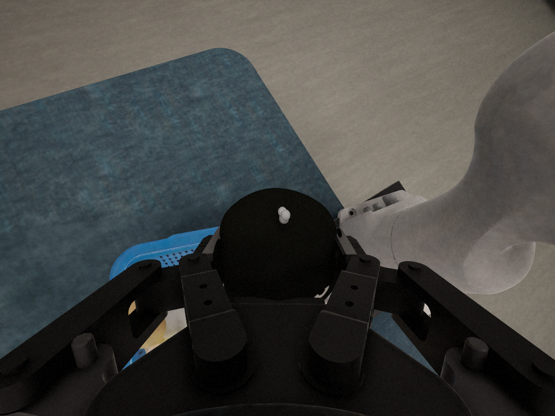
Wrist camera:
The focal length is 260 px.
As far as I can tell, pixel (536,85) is 142 mm from the camera.
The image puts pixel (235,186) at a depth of 467 mm.
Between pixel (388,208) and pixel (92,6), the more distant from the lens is pixel (92,6).
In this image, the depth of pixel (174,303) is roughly 110 mm.
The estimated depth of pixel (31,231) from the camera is 380 mm.
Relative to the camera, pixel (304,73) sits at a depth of 1505 mm.
